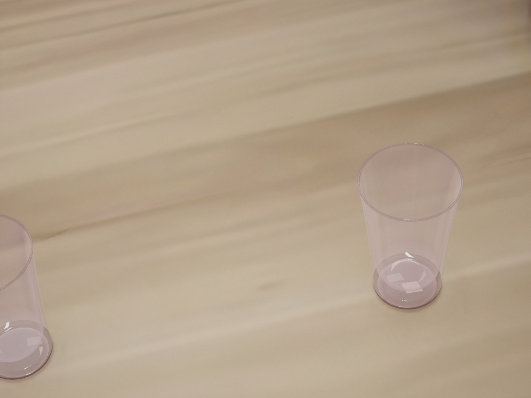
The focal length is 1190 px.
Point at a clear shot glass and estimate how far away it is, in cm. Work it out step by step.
Pixel: (405, 236)
Opposite edges: (364, 215), (449, 234)
Size in the image = sqrt((449 - 364)**2 + (234 - 215)**2) = 87 px
Real size ~ 2.9 cm
Distance from the camera = focal length * real size / size in the image = 1190 * 2.9 / 87 = 39.7 cm
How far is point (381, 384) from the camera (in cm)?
39.1
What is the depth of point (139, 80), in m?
0.497
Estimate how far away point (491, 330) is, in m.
0.402
